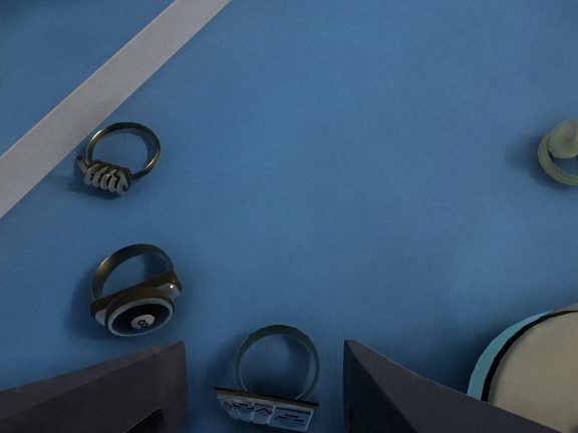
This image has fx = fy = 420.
The real-world width of the ring at pixel <248, 403> is close to 0.7 inches.
